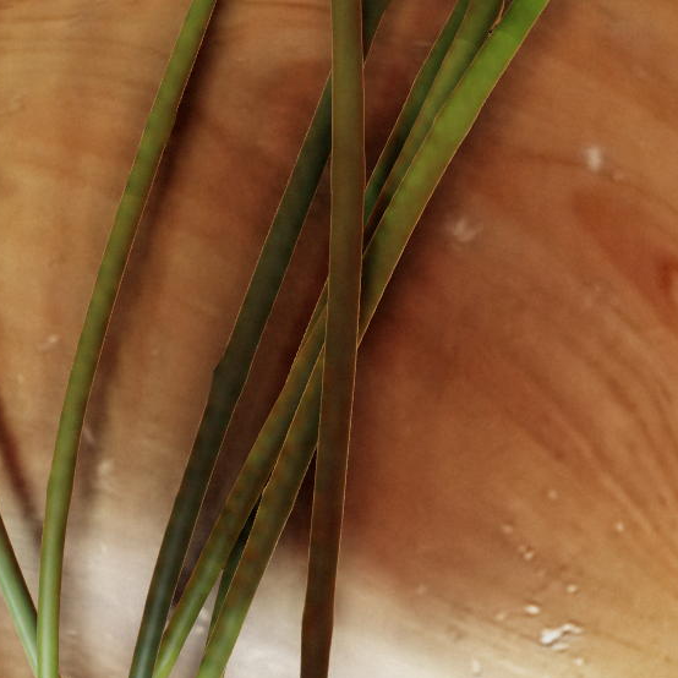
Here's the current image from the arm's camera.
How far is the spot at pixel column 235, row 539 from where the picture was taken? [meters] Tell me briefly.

The depth is 0.093 metres.

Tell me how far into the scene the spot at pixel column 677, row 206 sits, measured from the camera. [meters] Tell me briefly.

The depth is 0.102 metres.

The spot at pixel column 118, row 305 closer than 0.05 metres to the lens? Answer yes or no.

no

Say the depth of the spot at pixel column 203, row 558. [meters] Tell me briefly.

Its depth is about 0.093 metres.

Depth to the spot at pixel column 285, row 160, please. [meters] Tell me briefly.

Around 0.101 metres.

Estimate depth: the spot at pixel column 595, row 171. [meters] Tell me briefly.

Roughly 0.101 metres.

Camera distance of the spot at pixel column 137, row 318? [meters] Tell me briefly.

It's 0.102 metres away.

